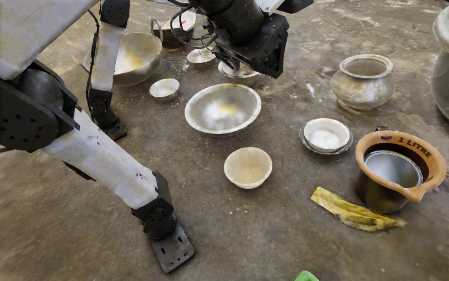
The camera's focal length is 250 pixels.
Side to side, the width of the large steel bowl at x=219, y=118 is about 9 in.
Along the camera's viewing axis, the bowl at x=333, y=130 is 27 in out.
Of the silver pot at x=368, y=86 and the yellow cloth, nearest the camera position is the yellow cloth.
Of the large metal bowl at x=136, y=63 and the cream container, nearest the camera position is the cream container.
